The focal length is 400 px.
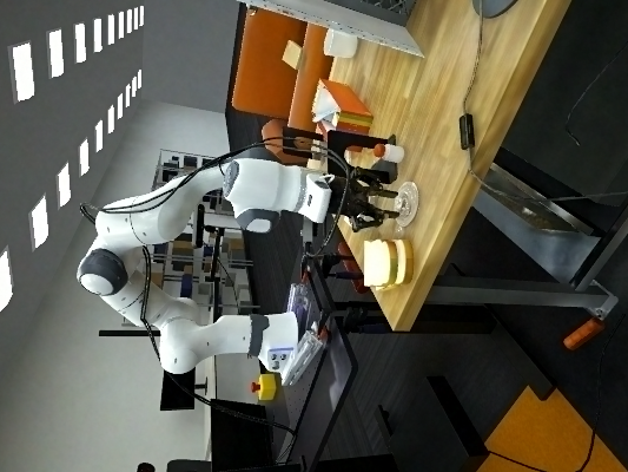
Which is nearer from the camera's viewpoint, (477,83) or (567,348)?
(477,83)

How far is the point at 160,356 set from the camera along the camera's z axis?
1.064m

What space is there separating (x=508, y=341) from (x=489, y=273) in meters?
0.297

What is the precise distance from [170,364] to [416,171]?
2.577 feet

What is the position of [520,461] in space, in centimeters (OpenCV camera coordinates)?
(70.8, 77.5, 136.0)

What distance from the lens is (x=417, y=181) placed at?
0.823 m

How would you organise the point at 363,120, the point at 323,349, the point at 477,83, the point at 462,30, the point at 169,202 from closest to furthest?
the point at 477,83, the point at 462,30, the point at 169,202, the point at 363,120, the point at 323,349

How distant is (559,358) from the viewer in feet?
4.128

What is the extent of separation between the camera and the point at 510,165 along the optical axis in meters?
1.349

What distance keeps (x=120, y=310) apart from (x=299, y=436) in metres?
0.689

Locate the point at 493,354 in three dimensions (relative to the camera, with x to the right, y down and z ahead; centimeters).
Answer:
(68.6, 45.4, 151.8)

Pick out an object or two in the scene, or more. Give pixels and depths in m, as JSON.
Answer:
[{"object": "book holder box", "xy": [358, 111], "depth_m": 1.044}, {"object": "clear plastic lid", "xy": [410, 198], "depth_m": 0.815}, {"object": "lamp cable", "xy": [468, 133], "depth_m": 0.665}]

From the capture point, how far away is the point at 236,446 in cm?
152.9

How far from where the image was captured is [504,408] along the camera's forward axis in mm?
1443

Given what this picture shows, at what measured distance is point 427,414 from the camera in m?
1.709

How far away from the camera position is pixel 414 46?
85.0 centimetres

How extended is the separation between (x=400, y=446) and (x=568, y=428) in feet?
2.861

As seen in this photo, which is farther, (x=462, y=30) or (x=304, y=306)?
(x=304, y=306)
